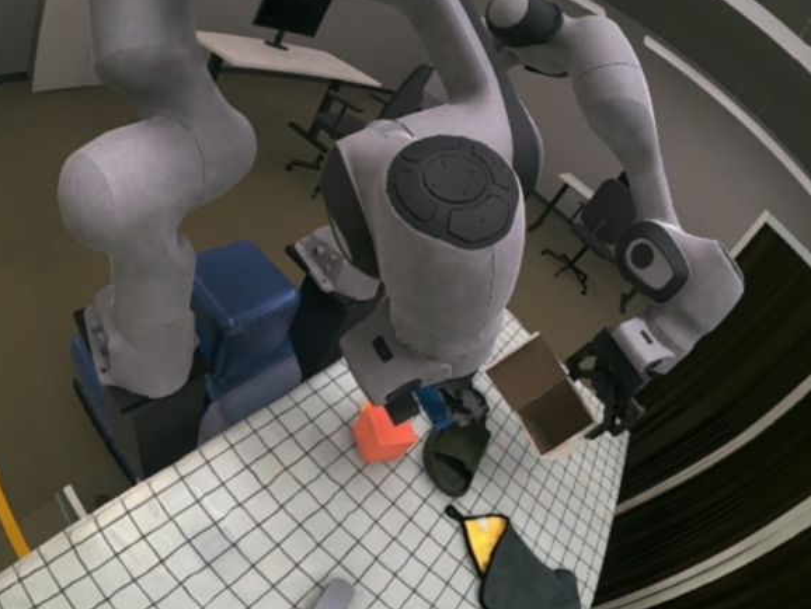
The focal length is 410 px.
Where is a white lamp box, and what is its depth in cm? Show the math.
Location: (546, 383)
Endpoints: (516, 417), (572, 380)
Size in the image = sqrt((572 - 516)**2 + (417 - 380)**2) = 67 px
True size ~ 9.9 cm
Depth = focal length * true size / size in the image = 410 * 9.9 / 67 = 60.6 cm
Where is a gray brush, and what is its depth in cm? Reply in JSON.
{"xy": [340, 599], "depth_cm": 41.5}
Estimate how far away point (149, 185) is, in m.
0.28
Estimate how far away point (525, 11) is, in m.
0.45
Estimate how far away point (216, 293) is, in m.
0.67
